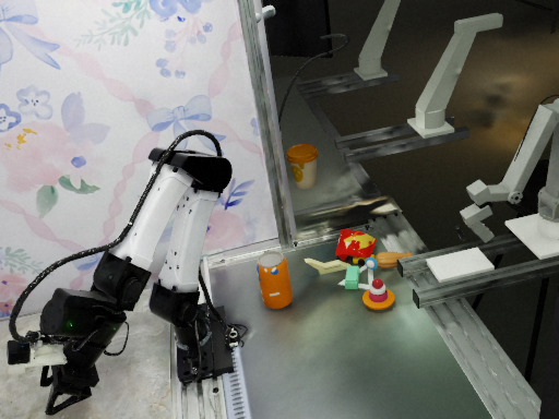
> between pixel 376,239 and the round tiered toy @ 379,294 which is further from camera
pixel 376,239
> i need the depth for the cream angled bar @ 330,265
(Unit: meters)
1.27
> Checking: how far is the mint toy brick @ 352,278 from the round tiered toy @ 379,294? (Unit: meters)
0.09
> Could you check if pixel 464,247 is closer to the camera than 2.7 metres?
yep
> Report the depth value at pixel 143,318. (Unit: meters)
1.25
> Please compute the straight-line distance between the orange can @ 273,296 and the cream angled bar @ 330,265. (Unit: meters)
0.17
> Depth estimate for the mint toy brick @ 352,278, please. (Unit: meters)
1.21
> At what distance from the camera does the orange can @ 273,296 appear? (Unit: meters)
1.18
